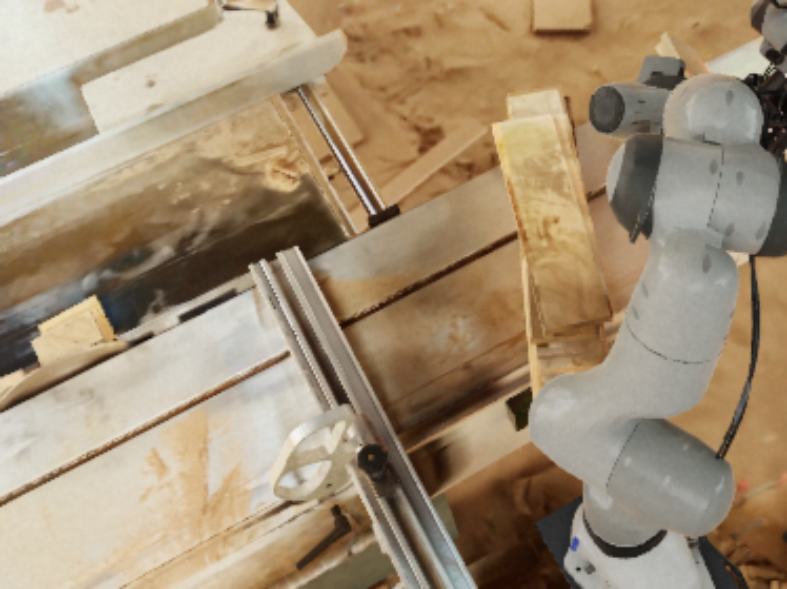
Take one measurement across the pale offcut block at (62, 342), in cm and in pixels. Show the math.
Actual size ≈ 10.1 cm
Opposite edges: (38, 355), (98, 325)
Size in the image = √((98 - 38)² + (355 - 325)²) = 67 px
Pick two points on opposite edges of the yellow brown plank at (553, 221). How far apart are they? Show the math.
Actual size ≈ 9.9 cm
Opposite edges: (518, 230), (580, 215)
Size in the image = √((580 - 518)² + (230 - 215)²) = 64 px
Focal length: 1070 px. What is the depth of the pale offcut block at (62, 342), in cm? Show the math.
Depth = focal length · actual size / size in the image = 1070 · 10.1 / 67 = 161.3 cm
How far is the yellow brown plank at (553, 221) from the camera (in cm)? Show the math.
Depth = focal length · actual size / size in the image = 1070 · 9.9 / 64 = 165.5 cm
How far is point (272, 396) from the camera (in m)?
1.673
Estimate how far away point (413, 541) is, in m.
1.481
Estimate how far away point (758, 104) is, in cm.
118.5
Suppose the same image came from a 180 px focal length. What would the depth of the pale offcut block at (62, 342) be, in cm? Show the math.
Depth = focal length · actual size / size in the image = 180 · 10.1 / 67 = 27.1 cm
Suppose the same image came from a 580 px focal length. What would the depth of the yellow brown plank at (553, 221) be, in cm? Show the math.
Depth = focal length · actual size / size in the image = 580 · 9.9 / 64 = 89.7 cm
